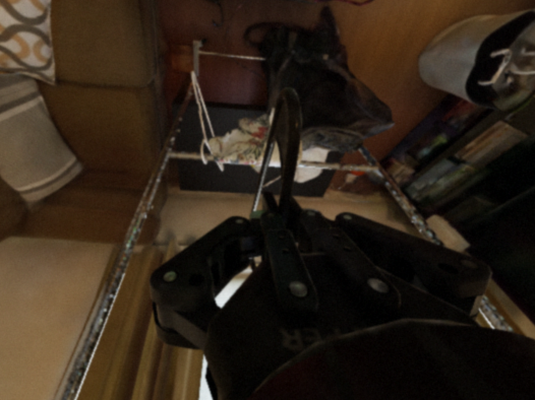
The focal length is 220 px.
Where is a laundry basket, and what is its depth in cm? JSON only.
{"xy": [498, 79], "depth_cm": 121.1}
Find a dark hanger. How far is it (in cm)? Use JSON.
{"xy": [292, 124], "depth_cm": 11.1}
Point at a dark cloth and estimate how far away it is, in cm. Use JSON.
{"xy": [344, 126], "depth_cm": 78.5}
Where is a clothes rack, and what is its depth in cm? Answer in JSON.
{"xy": [69, 385], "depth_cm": 27.7}
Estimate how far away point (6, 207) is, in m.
1.04
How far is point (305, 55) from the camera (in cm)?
117.8
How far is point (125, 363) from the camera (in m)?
0.88
